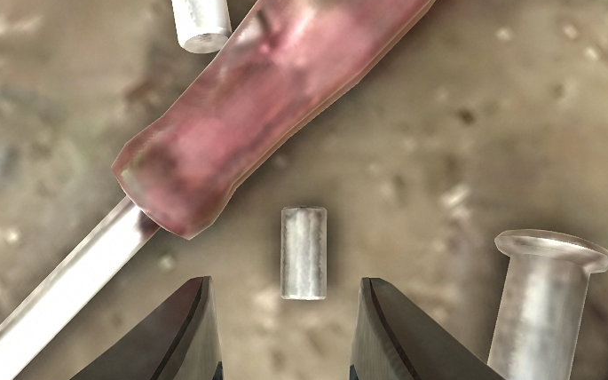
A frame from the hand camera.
What is the depth value of the point at (128,130)? Tell me briefly. Answer: The depth of the point at (128,130) is 0.132 m.
Could you estimate how far the small metal cylinder at (297,278) is from the camera? Answer in a sentence. Answer: In camera coordinates, the small metal cylinder at (297,278) has a depth of 0.116 m.
Estimate depth: the point at (84,65). Tell me briefly. Answer: The point at (84,65) is at a depth of 0.135 m.
What's the extra depth of the point at (143,22) beyond the point at (298,90)? Answer in a sentence. Answer: The depth of the point at (143,22) minus the depth of the point at (298,90) comes out to 0.027 m.
Can you tell how far the point at (572,225) is from the camera? Answer in a sentence. Answer: The point at (572,225) has a depth from the camera of 0.127 m.
For this image, determine the depth of the point at (248,242). Tell me briefly. Answer: The depth at the point at (248,242) is 0.128 m.
